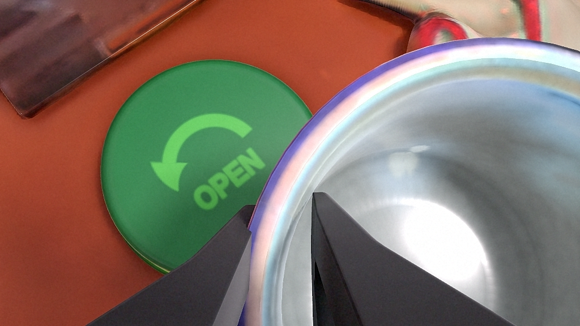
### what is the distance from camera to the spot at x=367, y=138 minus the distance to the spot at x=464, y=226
-4.6 cm.

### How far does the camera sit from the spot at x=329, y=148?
9.9 cm.

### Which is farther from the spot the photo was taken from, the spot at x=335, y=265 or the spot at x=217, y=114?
The spot at x=217, y=114.

